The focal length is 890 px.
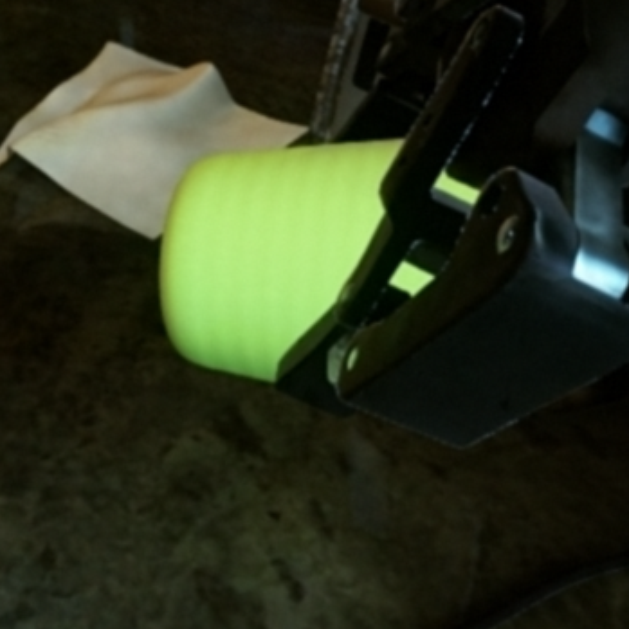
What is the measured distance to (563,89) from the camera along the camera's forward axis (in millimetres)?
137

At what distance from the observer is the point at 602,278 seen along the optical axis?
12.8 cm

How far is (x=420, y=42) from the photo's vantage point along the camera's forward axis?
0.672 ft

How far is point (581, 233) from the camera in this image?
5.05 inches

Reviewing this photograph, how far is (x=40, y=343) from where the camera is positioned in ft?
1.142

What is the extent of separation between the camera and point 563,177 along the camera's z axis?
0.139m

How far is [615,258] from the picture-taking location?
0.423ft

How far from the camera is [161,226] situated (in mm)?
429

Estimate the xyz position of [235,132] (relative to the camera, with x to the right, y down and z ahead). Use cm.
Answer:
(-4.9, -11.2, 54.0)

